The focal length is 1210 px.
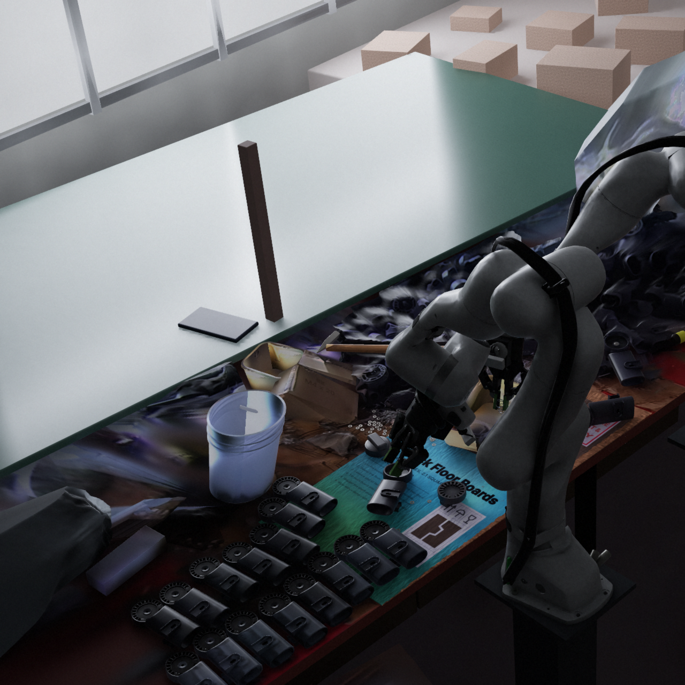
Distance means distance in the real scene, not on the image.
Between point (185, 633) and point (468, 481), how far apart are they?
719mm

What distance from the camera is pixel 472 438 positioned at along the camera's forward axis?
250.9 cm

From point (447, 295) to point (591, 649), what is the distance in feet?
2.676

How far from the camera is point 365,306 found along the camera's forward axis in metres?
3.261

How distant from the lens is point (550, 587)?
2296 mm

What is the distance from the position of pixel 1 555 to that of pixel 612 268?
1.699m

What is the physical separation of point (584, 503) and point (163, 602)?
1152mm

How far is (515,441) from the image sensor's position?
2128 mm

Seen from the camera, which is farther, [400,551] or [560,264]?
[400,551]

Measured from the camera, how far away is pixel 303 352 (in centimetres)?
304.9

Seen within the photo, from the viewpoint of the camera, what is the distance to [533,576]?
7.595ft

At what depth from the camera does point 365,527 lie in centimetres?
254.9

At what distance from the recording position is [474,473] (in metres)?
2.691

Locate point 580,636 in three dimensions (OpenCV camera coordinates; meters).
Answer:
(0.473, 0.583, 2.409)

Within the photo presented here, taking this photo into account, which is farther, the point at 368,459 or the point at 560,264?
the point at 368,459

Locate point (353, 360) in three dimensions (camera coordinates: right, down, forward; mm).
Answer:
(28, 45, 3050)

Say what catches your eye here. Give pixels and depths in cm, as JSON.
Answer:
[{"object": "white plastic bucket", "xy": [252, 430], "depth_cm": 277.3}, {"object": "dark grey housing tube", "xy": [391, 545], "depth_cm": 247.2}]

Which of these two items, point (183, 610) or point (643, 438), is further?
point (643, 438)
